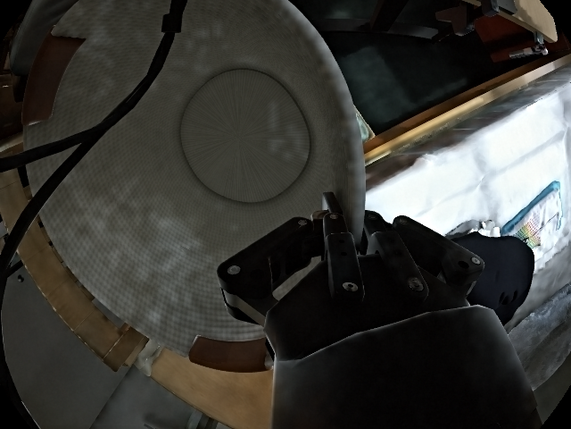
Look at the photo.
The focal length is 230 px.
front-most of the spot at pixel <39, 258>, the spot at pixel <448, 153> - The spot at pixel <39, 258>
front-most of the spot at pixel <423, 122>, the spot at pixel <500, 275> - The spot at pixel <500, 275>
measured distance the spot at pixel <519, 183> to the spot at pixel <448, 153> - 25.8 centimeters
